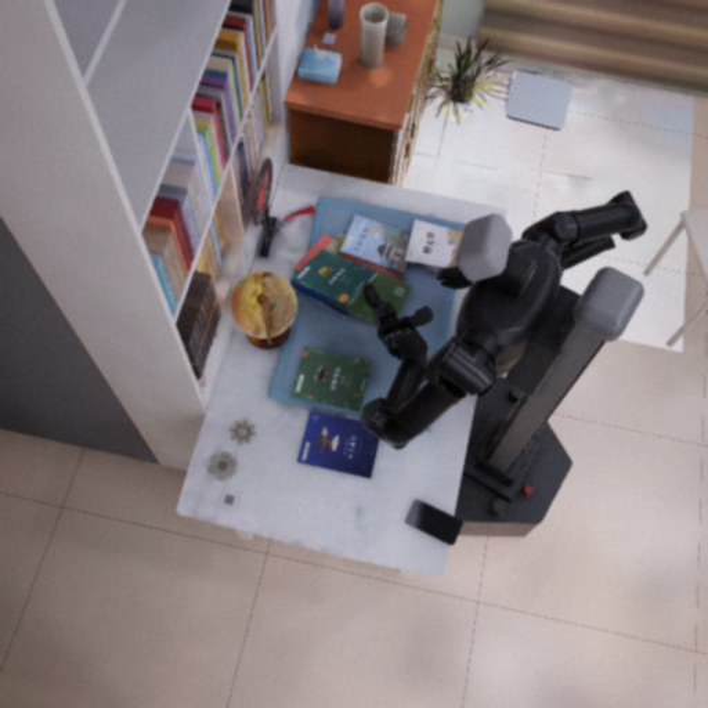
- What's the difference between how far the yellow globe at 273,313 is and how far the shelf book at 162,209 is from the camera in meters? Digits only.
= 0.54
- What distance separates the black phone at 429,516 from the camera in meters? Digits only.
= 2.29
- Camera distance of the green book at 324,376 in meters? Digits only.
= 2.45
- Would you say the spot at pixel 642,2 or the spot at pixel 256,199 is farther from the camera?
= spot at pixel 642,2
